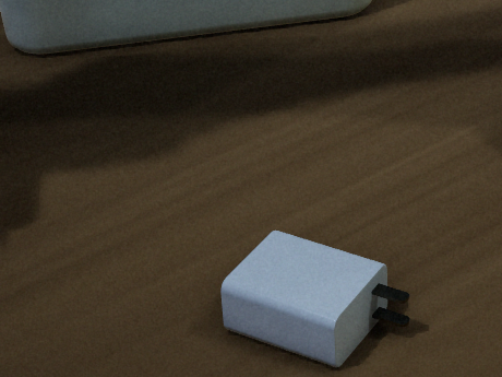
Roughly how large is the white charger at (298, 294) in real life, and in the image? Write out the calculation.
Real size ≈ 6.6 cm
Edges: (231, 272), (377, 321)
Apparent size = sqrt((377 - 231)^2 + (321 - 272)^2) = 154 px
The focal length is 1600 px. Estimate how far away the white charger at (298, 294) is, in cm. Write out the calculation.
Depth = focal length * real size / apparent size = 1600 * 6.6 / 154 = 68.6 cm
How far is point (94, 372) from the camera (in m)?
0.674
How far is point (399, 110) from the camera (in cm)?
84.9
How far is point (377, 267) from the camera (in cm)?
68.7
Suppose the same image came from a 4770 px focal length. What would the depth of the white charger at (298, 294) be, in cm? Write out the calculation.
Depth = focal length * real size / apparent size = 4770 * 6.6 / 154 = 204.4 cm
